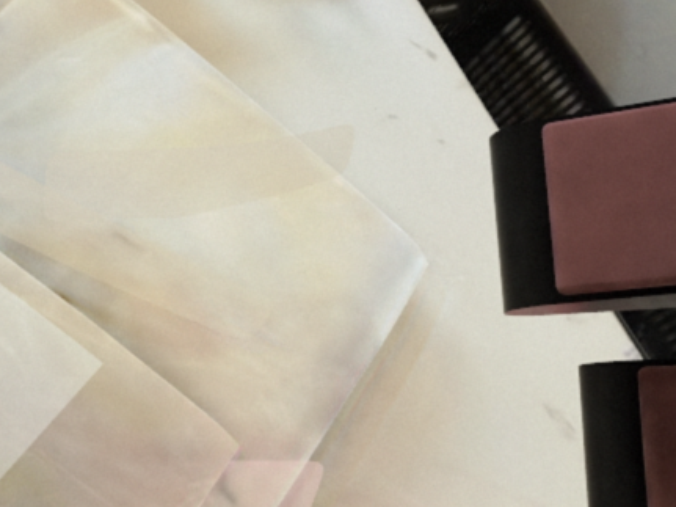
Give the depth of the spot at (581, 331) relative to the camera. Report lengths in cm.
60.0
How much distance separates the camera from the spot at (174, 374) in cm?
38.4
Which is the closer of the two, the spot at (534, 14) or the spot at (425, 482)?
spot at (425, 482)
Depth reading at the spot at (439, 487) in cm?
48.0
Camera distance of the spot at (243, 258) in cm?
43.5
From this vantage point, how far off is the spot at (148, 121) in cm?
44.7
